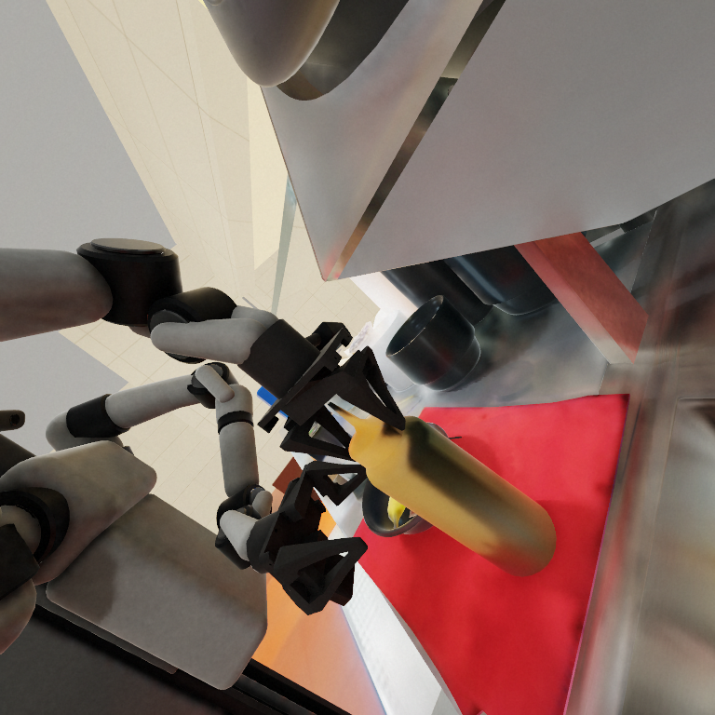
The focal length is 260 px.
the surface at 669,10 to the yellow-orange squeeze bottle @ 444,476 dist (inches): 10.0
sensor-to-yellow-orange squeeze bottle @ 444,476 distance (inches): 9.0
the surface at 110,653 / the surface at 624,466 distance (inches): 26.7
